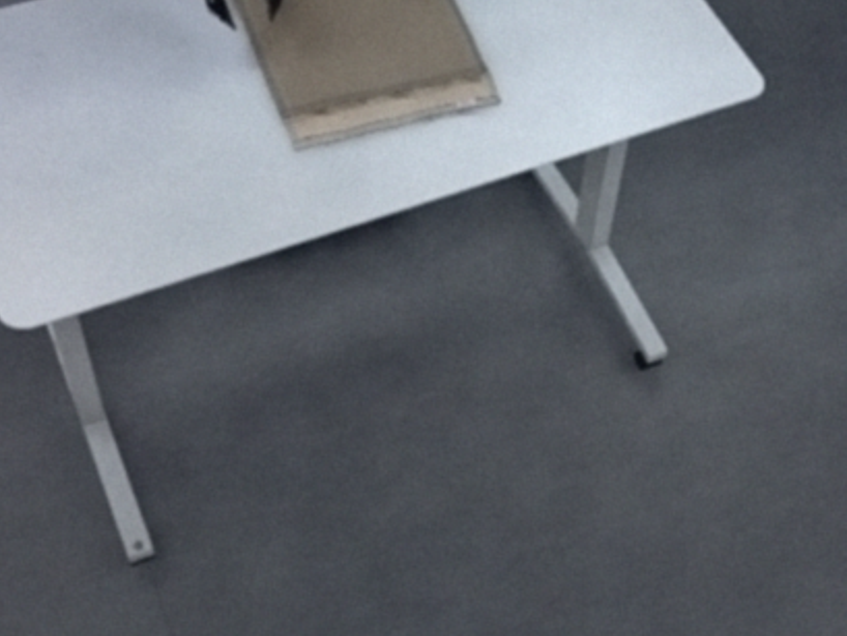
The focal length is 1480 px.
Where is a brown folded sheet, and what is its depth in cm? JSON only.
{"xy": [355, 23], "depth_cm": 234.7}
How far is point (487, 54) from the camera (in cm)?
235.1
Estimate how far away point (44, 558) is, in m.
2.563
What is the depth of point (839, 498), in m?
2.845
